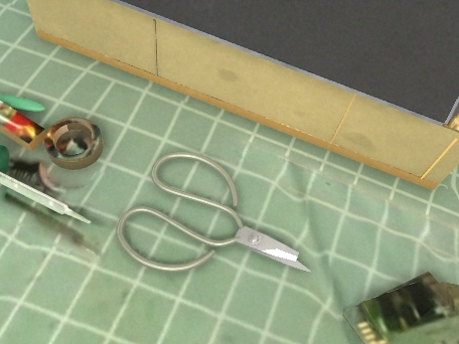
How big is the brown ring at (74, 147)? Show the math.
Physical size ≈ 5.7 cm
Edges: (47, 152), (101, 134)
Size in pixels = √((101 − 47)² + (152 − 134)²) = 57 px
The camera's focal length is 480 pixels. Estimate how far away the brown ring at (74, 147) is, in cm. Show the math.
Depth = focal length × physical size / size in pixels = 480 × 5.7 / 57 = 48.0 cm
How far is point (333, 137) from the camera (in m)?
0.547
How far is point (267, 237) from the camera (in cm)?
49.2
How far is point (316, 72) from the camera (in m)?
0.444
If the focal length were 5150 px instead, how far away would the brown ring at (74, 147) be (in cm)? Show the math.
Depth = focal length × physical size / size in pixels = 5150 × 5.7 / 57 = 515.0 cm
